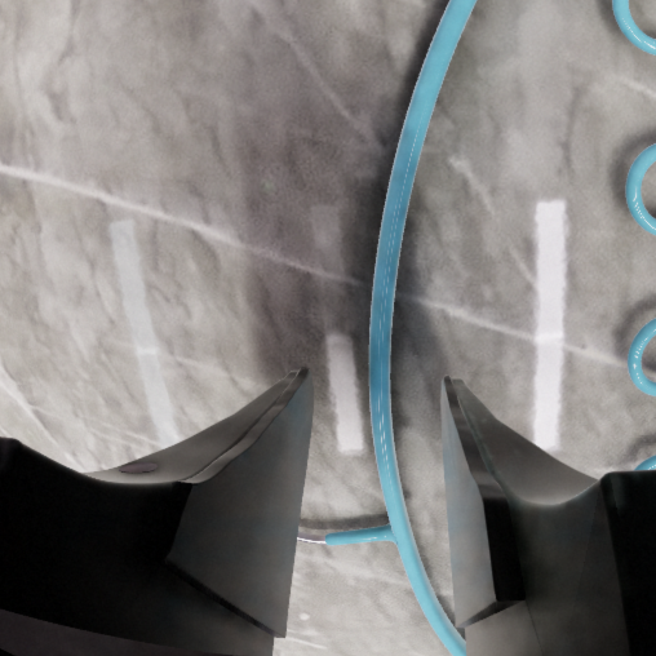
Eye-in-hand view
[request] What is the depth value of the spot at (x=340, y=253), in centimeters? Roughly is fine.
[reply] 15 centimeters
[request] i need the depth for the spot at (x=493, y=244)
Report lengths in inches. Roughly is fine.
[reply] 5 inches
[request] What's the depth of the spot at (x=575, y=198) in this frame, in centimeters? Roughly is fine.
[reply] 13 centimeters
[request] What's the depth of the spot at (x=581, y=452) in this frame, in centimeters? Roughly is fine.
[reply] 16 centimeters
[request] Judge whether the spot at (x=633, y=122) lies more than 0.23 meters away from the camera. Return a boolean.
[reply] false
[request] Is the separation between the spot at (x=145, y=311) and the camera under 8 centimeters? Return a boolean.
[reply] false
